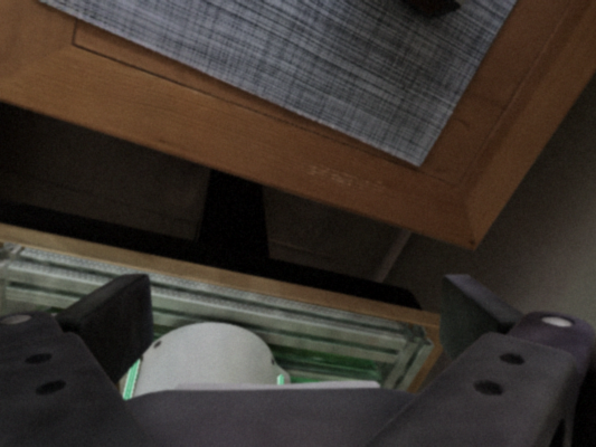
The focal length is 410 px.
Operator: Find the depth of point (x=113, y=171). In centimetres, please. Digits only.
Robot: 110.8
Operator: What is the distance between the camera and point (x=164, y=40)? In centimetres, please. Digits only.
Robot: 42.0
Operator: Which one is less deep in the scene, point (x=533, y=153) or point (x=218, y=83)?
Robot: point (x=218, y=83)
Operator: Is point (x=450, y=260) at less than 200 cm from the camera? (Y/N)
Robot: Y
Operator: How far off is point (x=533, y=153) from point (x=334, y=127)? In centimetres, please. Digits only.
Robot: 27.5
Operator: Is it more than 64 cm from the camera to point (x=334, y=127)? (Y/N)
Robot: N
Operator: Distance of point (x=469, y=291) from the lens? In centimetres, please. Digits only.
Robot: 10.0
